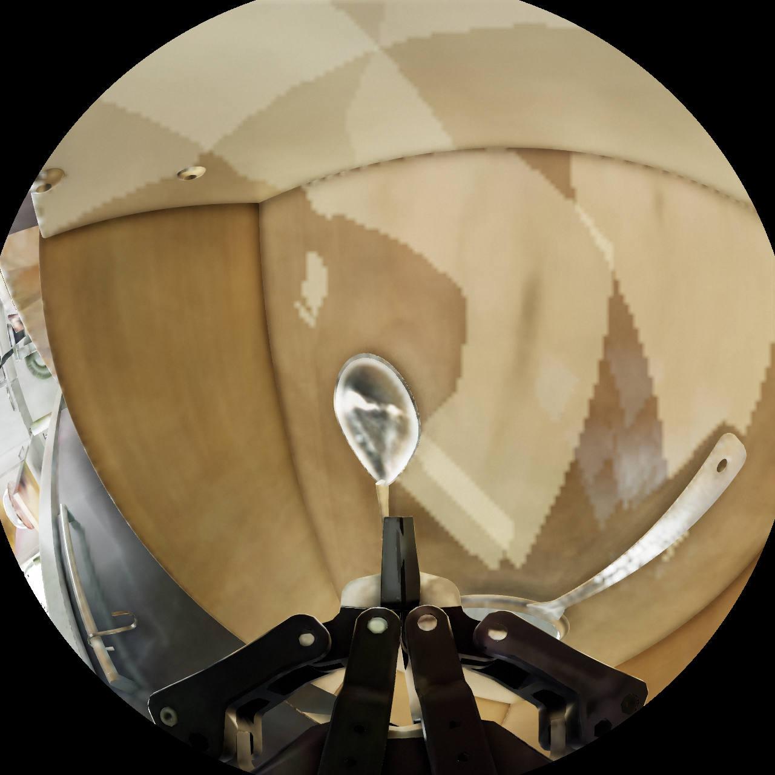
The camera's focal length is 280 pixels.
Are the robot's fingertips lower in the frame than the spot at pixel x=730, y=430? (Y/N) Y
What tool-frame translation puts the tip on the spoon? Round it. left by 0.01 m, up by 0.04 m, forward by 0.01 m
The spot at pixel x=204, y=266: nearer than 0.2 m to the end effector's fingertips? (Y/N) Y
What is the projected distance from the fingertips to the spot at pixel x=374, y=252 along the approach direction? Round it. 0.01 m
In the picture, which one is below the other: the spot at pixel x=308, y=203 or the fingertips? the fingertips
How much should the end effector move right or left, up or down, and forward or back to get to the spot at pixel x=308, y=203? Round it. left by 0.03 m, up by 0.12 m, forward by 0.02 m
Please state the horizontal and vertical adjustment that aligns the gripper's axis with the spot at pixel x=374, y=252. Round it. left by 0.01 m, up by 0.10 m
